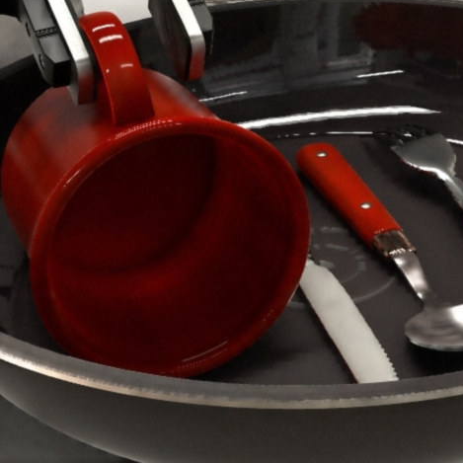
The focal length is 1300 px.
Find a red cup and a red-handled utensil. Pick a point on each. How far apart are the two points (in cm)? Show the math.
Red cup: at (185, 264), depth ~ 48.4 cm
Red-handled utensil: at (344, 184), depth ~ 53.0 cm
Difference across the image ~ 6.5 cm
Depth difference = 53.0 - 48.4 = 4.6 cm
Total distance = sqrt(difference across the image**2 + depth difference**2) = sqrt(6.5**2 + 4.6**2) = 8.0 cm
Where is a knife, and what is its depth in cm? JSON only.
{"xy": [320, 280], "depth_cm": 47.7}
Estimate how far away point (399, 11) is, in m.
0.604
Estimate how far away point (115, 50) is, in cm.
40.4
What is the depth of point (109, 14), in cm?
41.7
